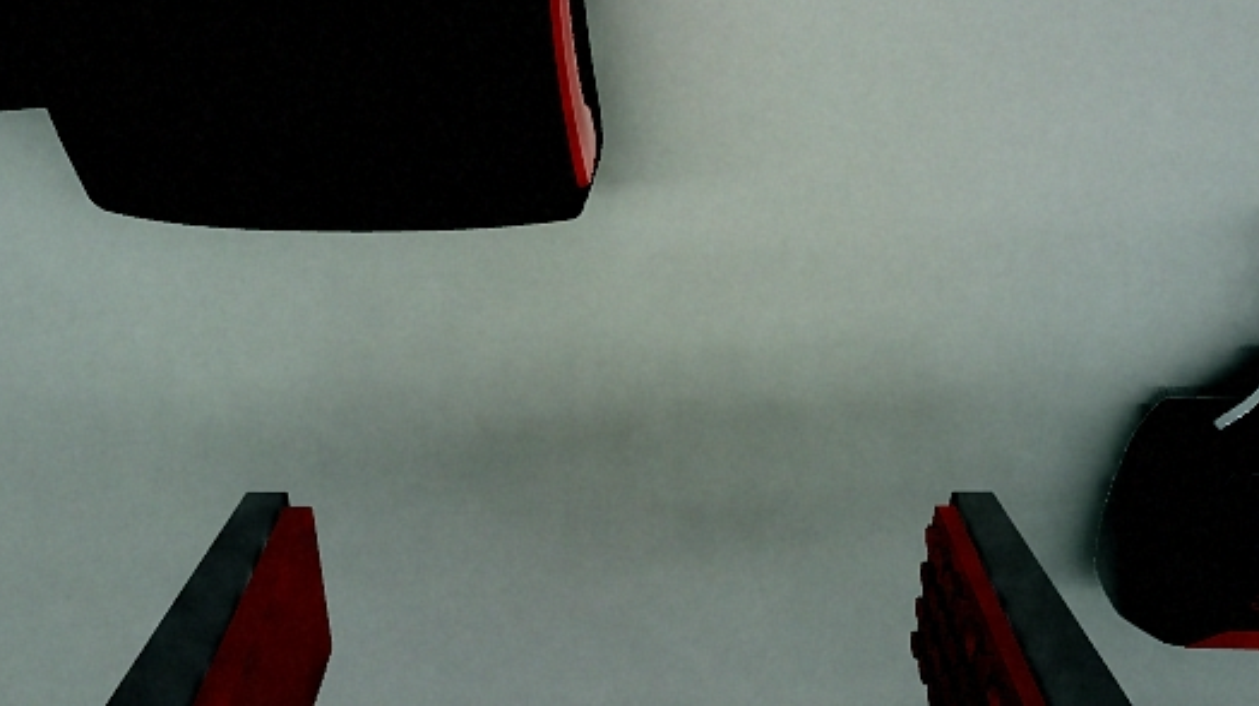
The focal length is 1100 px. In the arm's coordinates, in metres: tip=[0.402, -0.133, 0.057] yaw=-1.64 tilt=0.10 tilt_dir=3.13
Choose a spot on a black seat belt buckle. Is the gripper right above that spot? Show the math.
Black seat belt buckle: at (364, 97)
Spot straight below the gripper: (618, 269)
Offset right in the image ≈ -0.032 m
Offset up in the image ≈ 0.044 m
Image right, in the arm's axes = (cos(yaw), sin(yaw)) = (cos(-1.64), sin(-1.64)) = (-0.069, -0.998)
Image up, in the arm's axes = (-sin(yaw), cos(yaw)) = (0.998, -0.069)
Move = offset right · image right + offset up · image up = -0.032 · (-0.069, -0.998) + 0.044 · (0.998, -0.069) = (0.046, 0.029) m
Target = tip + move = (0.402, -0.133) + (0.046, 0.029) = (0.448, -0.104) m
Length of the move = √(0.046² + 0.029²) = 0.054 m
Lined up (within 0.02 m)? 0.054 ≥ 0.02, so no
